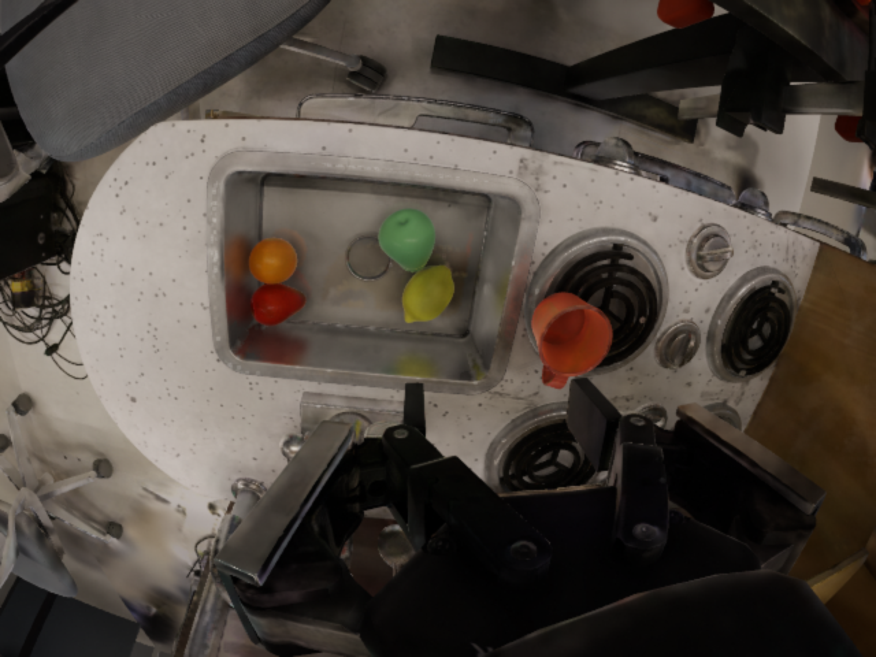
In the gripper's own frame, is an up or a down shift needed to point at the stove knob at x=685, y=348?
down
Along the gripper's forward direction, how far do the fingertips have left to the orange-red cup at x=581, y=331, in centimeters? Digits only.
15.4
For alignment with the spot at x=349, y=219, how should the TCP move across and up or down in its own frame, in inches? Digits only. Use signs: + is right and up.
-3.6, 2.3
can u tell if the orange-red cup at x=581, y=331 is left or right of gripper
right
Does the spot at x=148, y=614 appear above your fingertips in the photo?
nope
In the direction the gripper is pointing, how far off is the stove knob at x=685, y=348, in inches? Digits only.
6.7
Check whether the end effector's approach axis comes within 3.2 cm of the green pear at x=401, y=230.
nope
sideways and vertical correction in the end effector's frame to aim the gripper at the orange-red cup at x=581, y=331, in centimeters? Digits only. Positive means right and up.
9.8, -2.6
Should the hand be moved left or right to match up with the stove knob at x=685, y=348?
right
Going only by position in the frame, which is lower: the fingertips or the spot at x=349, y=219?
the fingertips
